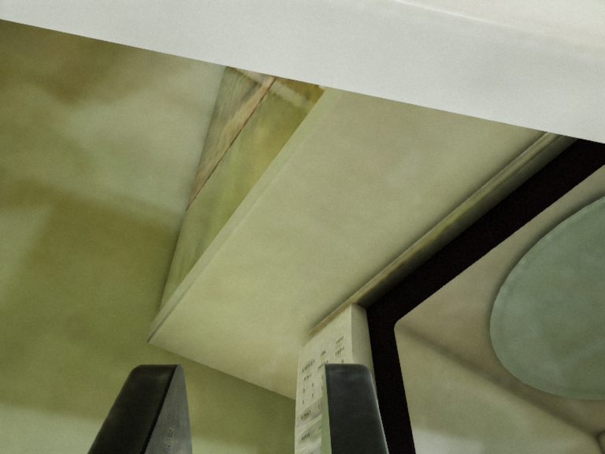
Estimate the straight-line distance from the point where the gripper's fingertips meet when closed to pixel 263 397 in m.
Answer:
0.643

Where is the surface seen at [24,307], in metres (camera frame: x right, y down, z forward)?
(-0.304, 0.088, 0.584)

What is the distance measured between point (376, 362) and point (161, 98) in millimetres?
733

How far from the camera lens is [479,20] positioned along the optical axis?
10.8cm

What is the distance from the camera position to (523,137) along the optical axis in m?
0.470

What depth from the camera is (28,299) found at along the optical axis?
593 mm

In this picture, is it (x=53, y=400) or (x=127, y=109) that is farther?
(x=127, y=109)

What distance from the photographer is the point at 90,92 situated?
91.7 cm

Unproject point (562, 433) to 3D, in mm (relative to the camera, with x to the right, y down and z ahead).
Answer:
(301, 239, 616)

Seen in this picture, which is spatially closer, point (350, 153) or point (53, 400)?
point (350, 153)

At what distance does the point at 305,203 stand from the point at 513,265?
0.654ft

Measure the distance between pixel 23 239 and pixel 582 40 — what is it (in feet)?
2.173

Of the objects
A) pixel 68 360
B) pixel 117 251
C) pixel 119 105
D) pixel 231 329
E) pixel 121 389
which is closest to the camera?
pixel 121 389

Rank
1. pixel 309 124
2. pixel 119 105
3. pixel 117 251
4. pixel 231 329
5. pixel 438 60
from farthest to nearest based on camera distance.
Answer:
pixel 119 105
pixel 117 251
pixel 231 329
pixel 309 124
pixel 438 60

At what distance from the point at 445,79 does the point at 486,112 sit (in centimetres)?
1.3

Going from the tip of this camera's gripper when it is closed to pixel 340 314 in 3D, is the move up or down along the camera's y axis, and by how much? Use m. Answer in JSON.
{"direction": "down", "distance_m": 0.064}

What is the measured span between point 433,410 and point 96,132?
0.666m

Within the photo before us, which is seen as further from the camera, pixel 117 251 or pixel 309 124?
pixel 117 251

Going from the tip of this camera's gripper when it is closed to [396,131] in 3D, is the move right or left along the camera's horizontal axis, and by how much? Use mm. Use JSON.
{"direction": "right", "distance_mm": 90}

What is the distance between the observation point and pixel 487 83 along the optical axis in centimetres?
11.6

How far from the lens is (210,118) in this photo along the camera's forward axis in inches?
43.38

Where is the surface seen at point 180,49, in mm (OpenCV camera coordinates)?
(-25, -37, 111)

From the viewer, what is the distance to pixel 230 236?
540 mm

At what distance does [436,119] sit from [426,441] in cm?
27.3

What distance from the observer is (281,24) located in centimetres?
10.8

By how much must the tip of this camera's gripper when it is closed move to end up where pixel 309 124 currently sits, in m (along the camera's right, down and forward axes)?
(0.014, -0.119, 0.386)

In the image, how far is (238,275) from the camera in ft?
1.887
